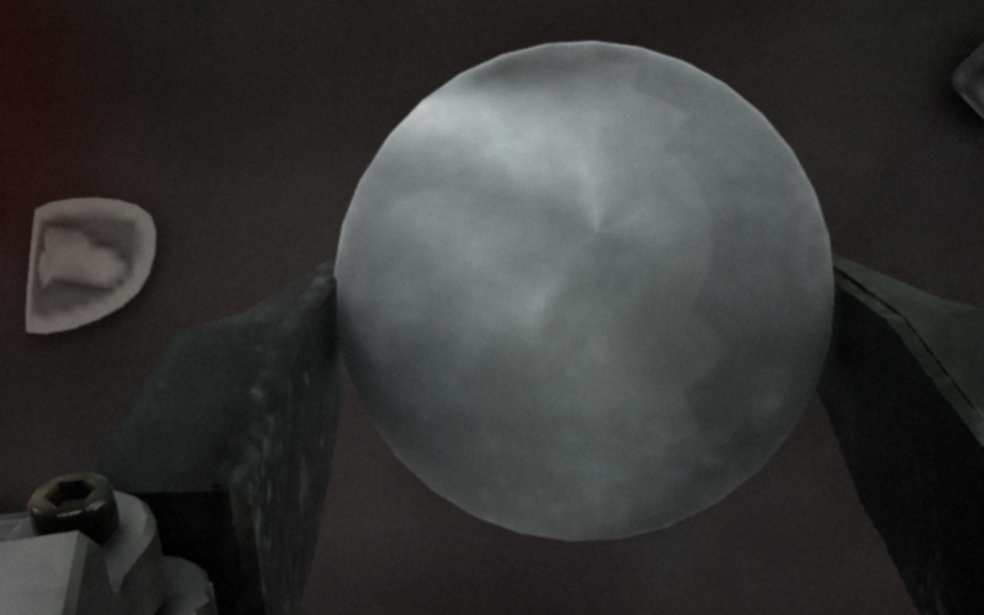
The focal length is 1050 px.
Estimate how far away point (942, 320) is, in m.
0.097
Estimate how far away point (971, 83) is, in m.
0.213
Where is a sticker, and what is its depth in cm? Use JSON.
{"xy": [106, 253], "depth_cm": 21.8}
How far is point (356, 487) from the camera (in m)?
0.210
